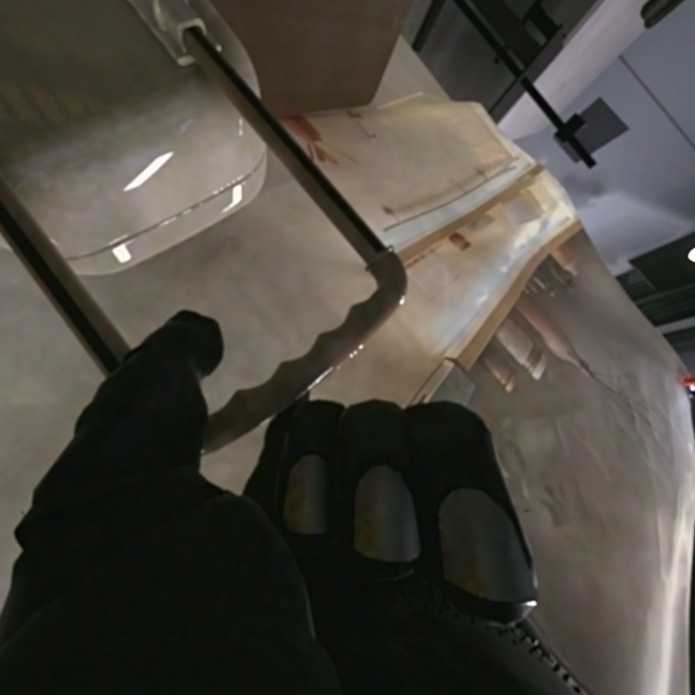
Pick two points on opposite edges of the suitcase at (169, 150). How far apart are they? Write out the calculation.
Physical size ≈ 13.1 cm
Opposite edges: (20, 262), (258, 85)
Apparent size = sqrt((258 - 20)^2 + (262 - 85)^2) = 297 px
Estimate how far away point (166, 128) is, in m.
0.125
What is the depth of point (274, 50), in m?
0.364
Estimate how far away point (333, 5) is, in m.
0.366
